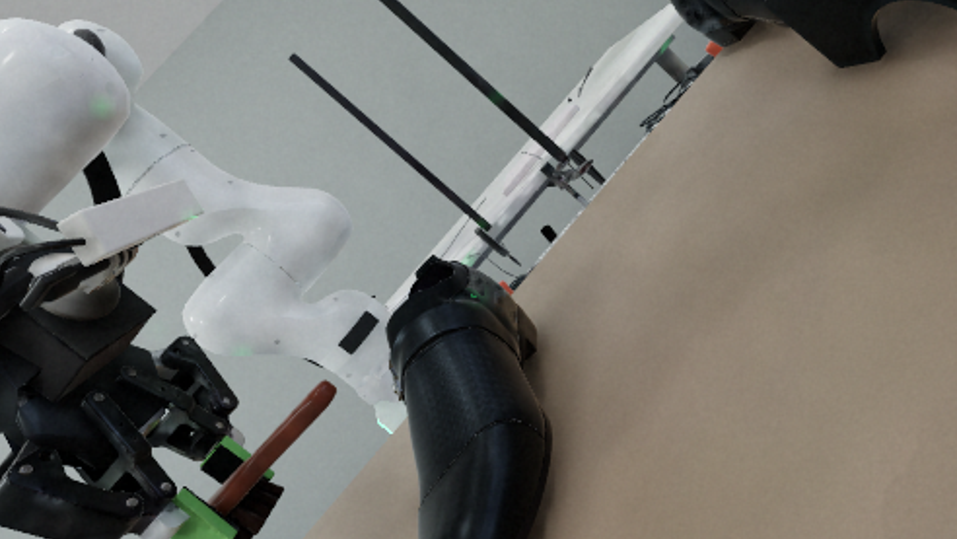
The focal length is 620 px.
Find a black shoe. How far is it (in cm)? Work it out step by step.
Position in the image: (452, 431)
Opposite edges: (412, 446), (550, 426)
Apparent size = √((550 - 412)² + (446 - 426)²) = 139 px
Real size ≈ 7.9 cm
Depth = focal length × real size / apparent size = 620 × 7.9 / 139 = 35.2 cm
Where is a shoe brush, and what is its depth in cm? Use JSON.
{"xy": [259, 499], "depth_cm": 34.2}
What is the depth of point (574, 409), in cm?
34.4
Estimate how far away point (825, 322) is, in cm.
23.1
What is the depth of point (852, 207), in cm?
26.9
